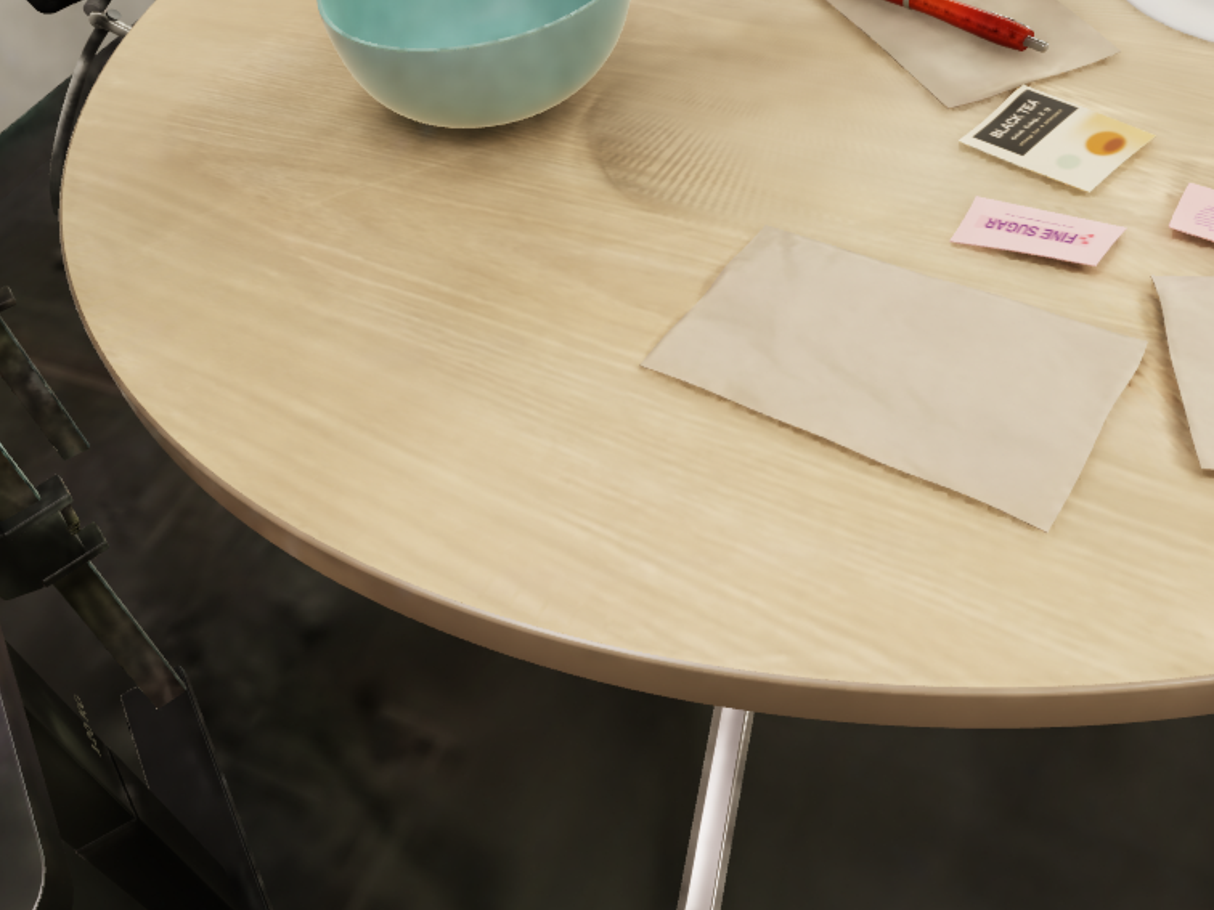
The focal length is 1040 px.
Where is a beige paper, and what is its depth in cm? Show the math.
Pixel: (831, 363)
Opposite edges: (714, 280), (1096, 437)
Size in pixels = √((1096 − 714)² + (437 − 280)²) = 413 px
True size ≈ 16.3 cm
Distance = focal length × true size / size in pixels = 1040 × 16.3 / 413 = 41.0 cm
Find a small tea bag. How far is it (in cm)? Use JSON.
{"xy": [1059, 137], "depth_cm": 48.9}
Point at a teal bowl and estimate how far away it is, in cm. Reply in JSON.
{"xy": [432, 16], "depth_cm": 63.4}
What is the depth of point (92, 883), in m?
1.096
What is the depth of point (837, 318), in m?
0.441
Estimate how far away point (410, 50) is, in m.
0.506
